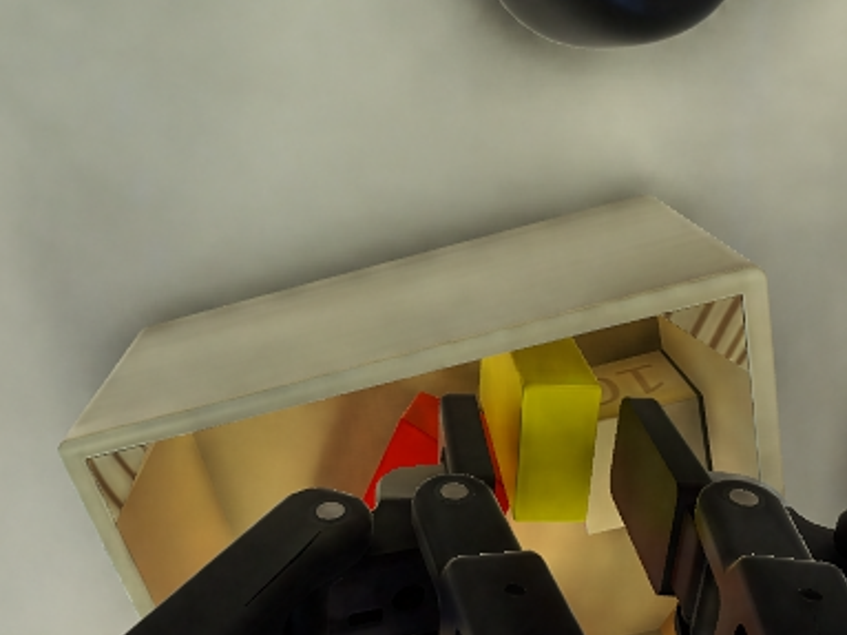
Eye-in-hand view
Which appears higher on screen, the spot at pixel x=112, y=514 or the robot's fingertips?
The robot's fingertips

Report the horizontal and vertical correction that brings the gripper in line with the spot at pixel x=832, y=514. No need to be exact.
Right 9 cm; down 5 cm

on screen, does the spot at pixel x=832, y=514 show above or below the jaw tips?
Below

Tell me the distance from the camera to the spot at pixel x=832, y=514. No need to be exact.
24 cm

